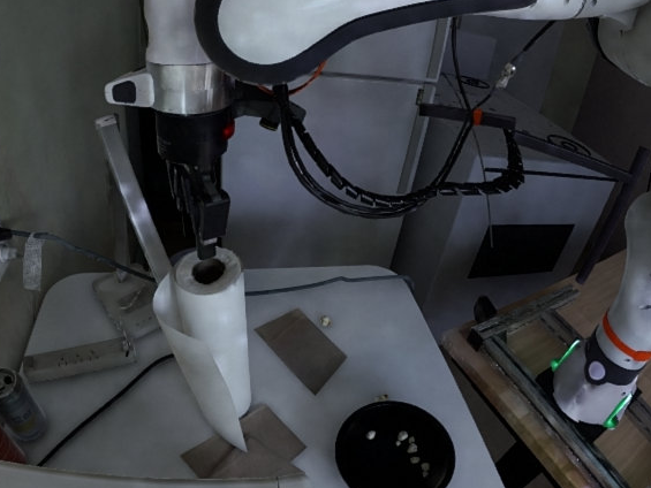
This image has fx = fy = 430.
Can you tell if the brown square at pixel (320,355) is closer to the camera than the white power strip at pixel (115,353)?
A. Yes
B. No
B
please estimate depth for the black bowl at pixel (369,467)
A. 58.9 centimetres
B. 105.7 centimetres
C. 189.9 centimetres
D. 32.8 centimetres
A
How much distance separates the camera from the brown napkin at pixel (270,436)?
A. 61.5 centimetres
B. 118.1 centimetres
A
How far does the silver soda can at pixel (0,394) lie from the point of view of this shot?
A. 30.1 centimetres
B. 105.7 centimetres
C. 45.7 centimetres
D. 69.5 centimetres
C
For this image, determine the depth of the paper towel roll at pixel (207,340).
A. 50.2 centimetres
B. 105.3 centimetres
A
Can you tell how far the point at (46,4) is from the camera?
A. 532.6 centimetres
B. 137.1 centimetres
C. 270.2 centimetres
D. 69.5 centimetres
D
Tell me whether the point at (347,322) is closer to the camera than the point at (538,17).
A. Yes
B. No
B
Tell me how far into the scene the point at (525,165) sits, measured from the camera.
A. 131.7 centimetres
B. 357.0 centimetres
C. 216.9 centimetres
A
